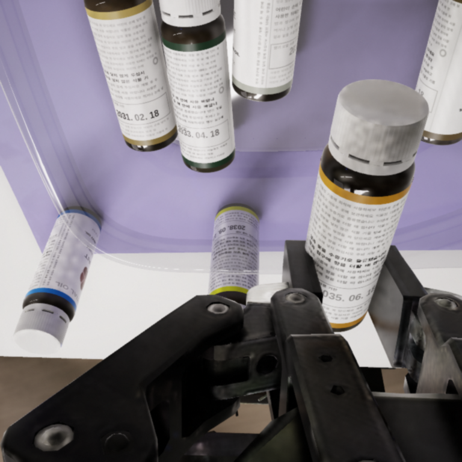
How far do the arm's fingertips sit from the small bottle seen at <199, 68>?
about 8.8 cm

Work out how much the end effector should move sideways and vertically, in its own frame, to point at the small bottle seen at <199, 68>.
4.7 cm to the left, 6.0 cm up

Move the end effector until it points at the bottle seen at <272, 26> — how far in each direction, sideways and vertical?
2.1 cm to the left, 7.4 cm up

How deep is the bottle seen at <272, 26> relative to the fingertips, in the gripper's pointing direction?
about 3.7 cm

